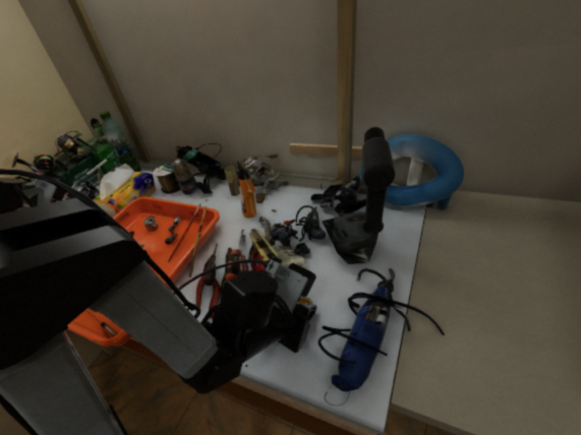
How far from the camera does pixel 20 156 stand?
3.171ft

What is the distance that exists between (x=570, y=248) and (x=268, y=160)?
0.719 m

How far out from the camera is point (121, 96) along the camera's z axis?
1.018 metres

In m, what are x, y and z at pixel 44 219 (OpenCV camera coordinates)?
(-0.185, 0.003, 0.210)

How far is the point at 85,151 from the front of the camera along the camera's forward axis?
103.8 cm

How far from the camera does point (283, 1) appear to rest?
0.716m

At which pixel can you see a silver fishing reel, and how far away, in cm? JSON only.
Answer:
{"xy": [256, 169], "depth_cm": 86.5}

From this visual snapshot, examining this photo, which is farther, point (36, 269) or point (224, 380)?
point (224, 380)

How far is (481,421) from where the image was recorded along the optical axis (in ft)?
1.434

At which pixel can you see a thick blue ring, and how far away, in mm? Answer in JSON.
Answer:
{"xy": [418, 152], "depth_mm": 756}

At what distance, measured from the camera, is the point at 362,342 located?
0.470 metres

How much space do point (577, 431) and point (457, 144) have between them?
555 millimetres

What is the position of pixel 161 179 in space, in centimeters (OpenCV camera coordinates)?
(-41.4, -10.7, 93.6)

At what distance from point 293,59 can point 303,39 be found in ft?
0.156

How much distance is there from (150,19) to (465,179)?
0.888 metres

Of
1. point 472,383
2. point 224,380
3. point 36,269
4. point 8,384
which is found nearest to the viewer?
point 36,269

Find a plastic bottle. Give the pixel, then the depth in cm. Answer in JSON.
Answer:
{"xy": [126, 151], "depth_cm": 102.7}

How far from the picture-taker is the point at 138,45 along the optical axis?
89.2cm

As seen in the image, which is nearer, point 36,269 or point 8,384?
point 36,269

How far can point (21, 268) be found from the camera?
15.9 cm
